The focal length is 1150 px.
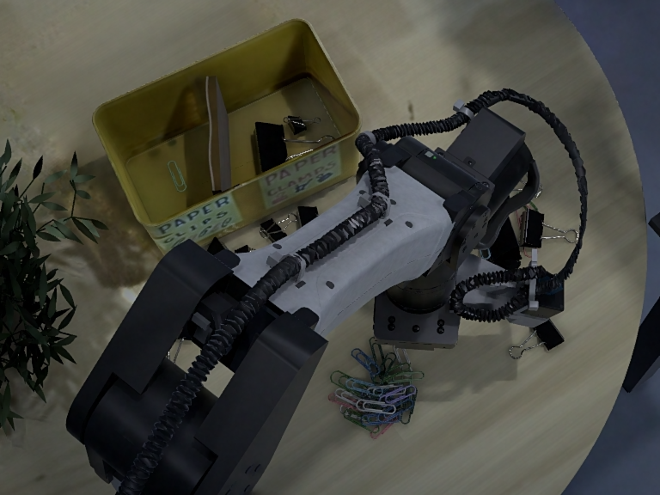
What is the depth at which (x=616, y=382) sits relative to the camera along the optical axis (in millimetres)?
986

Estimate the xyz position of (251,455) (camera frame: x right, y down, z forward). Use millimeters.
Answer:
(-39, 103, 569)

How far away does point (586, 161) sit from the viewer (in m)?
1.061

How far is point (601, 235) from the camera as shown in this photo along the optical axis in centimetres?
103.4

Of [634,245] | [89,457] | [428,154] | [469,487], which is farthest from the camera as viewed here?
[634,245]

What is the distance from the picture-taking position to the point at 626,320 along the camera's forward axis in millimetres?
1005

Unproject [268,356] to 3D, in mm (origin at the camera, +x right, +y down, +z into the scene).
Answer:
(-29, 52, 551)

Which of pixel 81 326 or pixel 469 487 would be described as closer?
pixel 469 487

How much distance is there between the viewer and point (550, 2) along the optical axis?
1123 millimetres

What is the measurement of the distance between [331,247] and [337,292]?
2.4 centimetres

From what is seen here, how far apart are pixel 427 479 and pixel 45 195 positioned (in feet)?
1.288

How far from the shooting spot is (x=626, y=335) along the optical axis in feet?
3.282

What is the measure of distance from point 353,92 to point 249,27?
0.416 feet

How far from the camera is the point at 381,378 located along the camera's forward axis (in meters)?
0.990

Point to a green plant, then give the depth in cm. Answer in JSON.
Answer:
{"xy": [22, 311], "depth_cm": 87.3}

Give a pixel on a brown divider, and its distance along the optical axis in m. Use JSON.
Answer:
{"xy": [220, 115], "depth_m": 1.024}

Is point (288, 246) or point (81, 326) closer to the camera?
point (288, 246)

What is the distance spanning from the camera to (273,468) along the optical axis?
38.42 inches

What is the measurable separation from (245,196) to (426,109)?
0.211 meters
